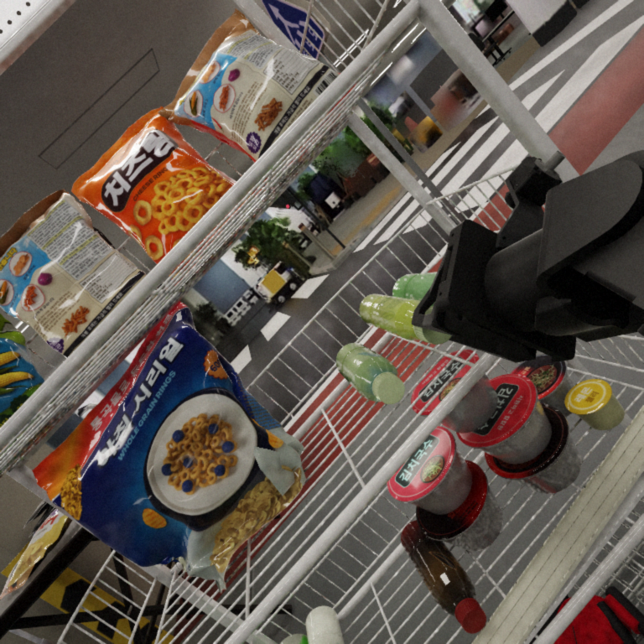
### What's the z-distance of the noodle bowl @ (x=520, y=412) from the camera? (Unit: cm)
Somewhere near 48.3cm.

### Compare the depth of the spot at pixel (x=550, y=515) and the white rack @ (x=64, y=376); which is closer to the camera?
The white rack @ (x=64, y=376), I think.

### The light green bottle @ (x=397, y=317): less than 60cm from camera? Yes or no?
Yes.

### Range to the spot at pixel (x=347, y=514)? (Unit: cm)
36.2cm from the camera.

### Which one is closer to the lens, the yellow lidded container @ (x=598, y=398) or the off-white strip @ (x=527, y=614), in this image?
It looks like the off-white strip is nearer.

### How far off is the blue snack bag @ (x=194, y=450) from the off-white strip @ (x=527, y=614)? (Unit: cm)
About 41.5cm.

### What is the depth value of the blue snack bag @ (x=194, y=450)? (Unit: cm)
About 44.8cm.

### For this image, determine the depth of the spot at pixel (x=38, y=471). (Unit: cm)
It's 51.3cm away.

